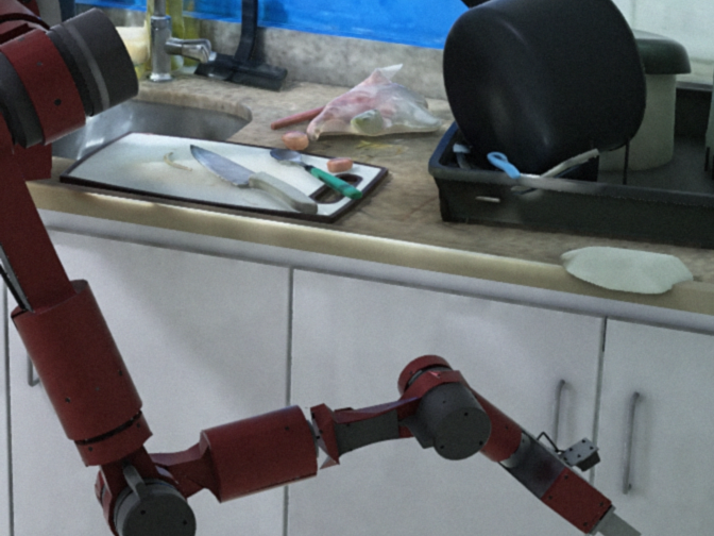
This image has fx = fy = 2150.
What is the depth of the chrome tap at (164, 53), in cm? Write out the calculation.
Real size ≈ 9.7 cm
Edge pixels: (162, 82), (167, 16)
Size in the image = √((167 − 162)² + (82 − 16)²) = 66 px
Depth = focal length × real size ÷ size in the image = 2150 × 9.7 ÷ 66 = 316.0 cm
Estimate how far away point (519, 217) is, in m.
2.593
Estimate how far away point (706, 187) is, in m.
2.742
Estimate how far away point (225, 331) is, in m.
2.675
